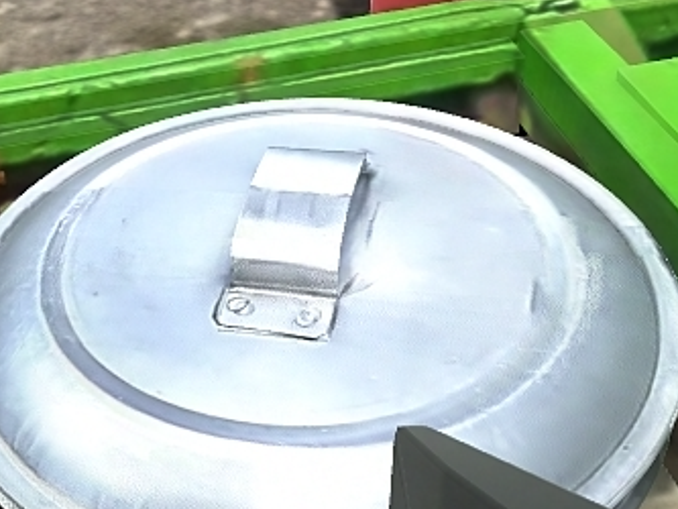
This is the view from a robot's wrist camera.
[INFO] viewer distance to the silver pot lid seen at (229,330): 373 mm
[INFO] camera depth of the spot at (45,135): 547 mm
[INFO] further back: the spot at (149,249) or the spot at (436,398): the spot at (149,249)
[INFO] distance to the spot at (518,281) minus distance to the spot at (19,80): -174 mm
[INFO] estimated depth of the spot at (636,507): 362 mm
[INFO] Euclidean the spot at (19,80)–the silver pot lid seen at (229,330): 263 mm
